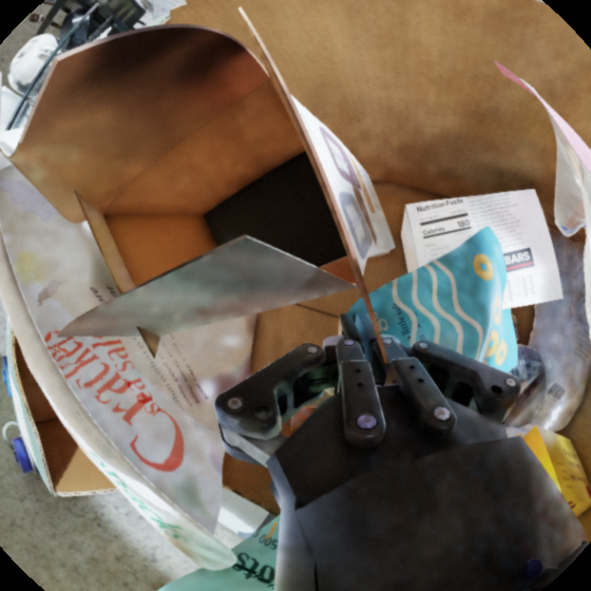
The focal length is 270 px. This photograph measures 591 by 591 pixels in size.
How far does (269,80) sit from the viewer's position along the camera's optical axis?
0.245 ft

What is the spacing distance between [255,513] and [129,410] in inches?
14.03

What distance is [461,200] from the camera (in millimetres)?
206

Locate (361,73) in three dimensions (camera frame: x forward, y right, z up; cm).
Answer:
(14.8, 5.0, 16.7)

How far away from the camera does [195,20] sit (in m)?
0.109

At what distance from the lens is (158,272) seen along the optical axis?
0.172 m

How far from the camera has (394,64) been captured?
127 millimetres

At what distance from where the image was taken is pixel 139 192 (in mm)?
134

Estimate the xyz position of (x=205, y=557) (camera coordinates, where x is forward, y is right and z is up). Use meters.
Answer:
(0.082, -0.045, -0.132)

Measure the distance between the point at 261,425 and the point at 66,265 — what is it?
0.178 m

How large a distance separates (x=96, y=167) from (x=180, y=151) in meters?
0.041

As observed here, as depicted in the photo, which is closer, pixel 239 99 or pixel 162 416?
pixel 239 99

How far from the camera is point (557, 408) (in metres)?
0.194

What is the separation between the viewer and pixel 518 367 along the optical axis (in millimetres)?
216

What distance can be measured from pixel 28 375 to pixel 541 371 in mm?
548

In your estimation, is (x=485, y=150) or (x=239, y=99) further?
(x=485, y=150)

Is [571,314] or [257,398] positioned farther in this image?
[571,314]
